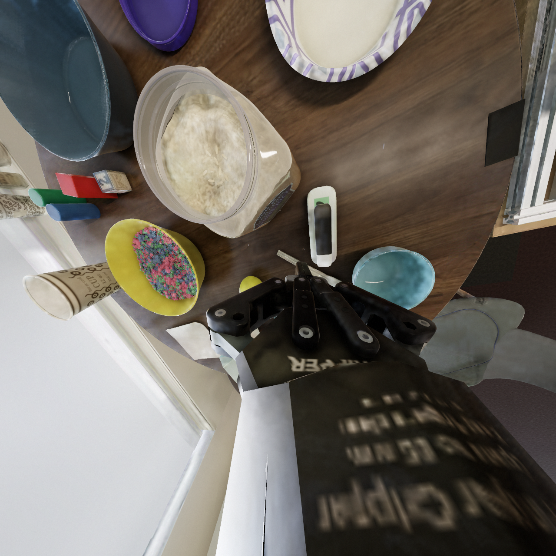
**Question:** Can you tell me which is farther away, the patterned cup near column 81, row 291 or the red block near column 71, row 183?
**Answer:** the patterned cup

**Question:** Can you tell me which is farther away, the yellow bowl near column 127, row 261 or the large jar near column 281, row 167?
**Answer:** the yellow bowl

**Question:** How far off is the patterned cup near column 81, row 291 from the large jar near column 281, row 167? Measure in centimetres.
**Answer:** around 39.5 centimetres

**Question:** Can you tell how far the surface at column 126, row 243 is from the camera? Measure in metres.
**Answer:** around 0.294 metres

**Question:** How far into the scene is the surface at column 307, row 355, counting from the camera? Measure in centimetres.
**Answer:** around 6.9 centimetres

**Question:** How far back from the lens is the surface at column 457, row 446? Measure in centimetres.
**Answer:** around 2.6 centimetres

